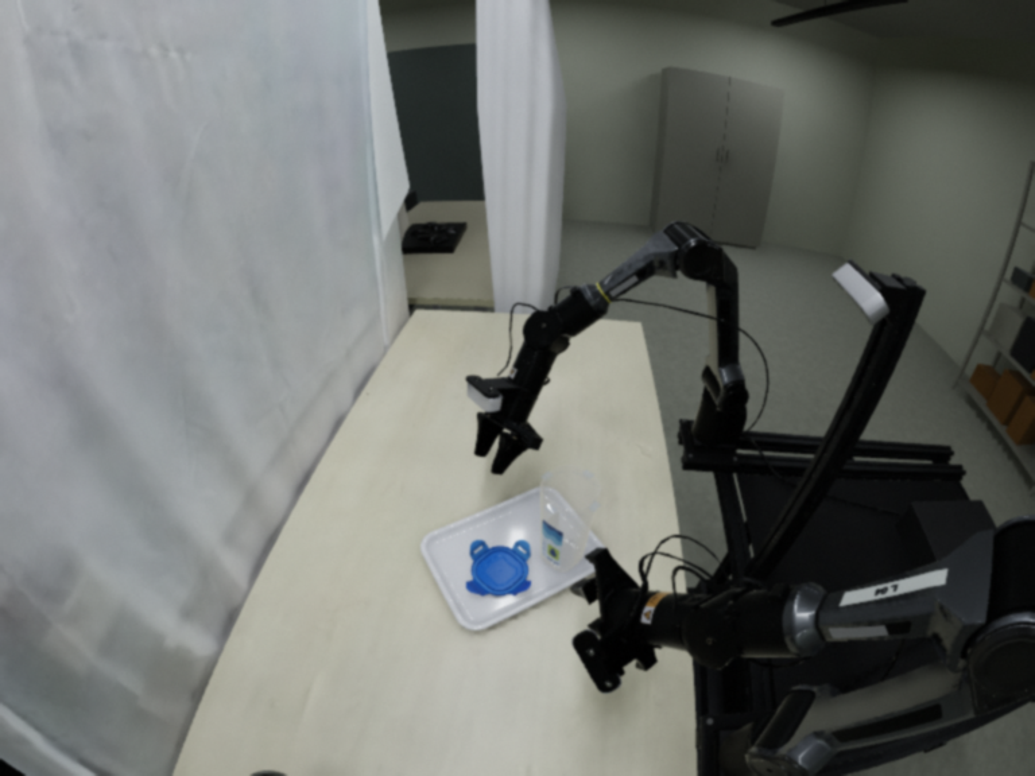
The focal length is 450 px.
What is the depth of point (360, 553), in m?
0.68
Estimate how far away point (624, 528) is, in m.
0.72
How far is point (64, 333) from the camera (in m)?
0.28
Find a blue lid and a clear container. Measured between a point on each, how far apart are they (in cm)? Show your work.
Blue lid: pixel (500, 571), depth ≈ 65.4 cm
Clear container: pixel (569, 497), depth ≈ 64.9 cm
Offset across the image ≈ 15.8 cm
Depth offset = 65.4 - 64.9 = 0.5 cm
Total distance = √(offset across the image² + depth offset²) = √(15.8² + 0.5²) = 15.8 cm
